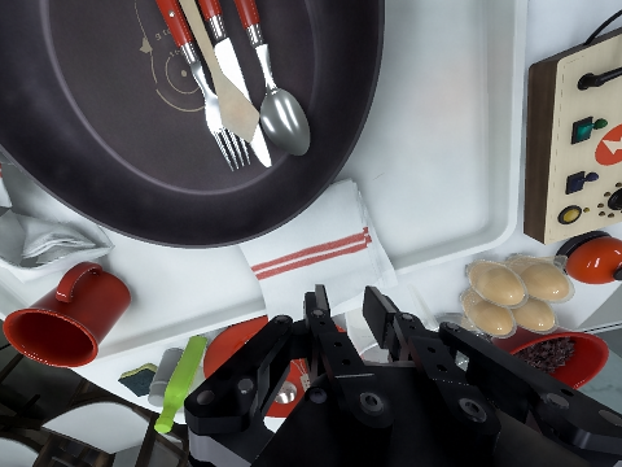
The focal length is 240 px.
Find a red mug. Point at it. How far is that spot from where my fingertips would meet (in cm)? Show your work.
Where the fingertips would meet: pixel (343, 299), depth: about 16.6 cm
Red mug: pixel (44, 331), depth: about 29.1 cm
Ahead = object depth - fingertip depth = 29.1 - 16.6 = 12.5 cm
Right of the fingertips: about -32.9 cm
Down from the fingertips: about 7.3 cm
Total distance = sqrt(ahead^2 + right^2 + down^2) = sqrt(12.5^2 + (-32.9)^2 + 7.3^2) = 35.9 cm
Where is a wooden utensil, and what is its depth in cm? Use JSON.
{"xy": [233, 119], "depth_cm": 23.0}
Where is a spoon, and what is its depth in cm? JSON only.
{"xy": [274, 113], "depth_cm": 23.4}
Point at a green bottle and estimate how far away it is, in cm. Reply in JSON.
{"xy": [180, 387], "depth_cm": 31.1}
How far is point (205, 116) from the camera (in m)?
0.23
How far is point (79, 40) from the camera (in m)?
0.21
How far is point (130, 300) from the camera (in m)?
0.33
